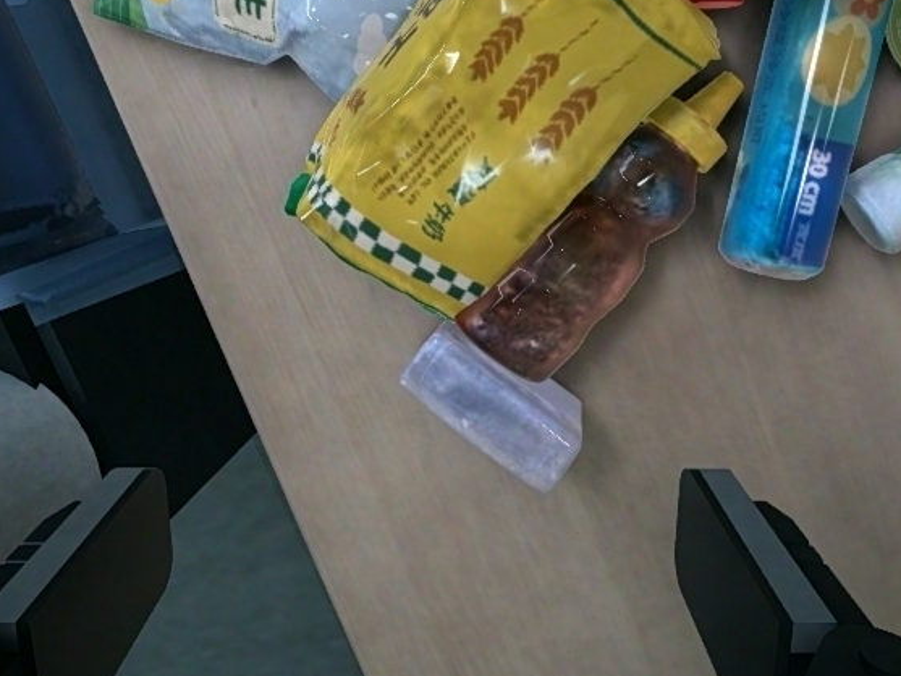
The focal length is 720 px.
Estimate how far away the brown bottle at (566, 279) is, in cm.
30.5
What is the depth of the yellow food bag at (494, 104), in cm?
28.5
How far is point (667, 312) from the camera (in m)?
0.356
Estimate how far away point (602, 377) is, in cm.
36.6
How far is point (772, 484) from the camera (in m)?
0.363
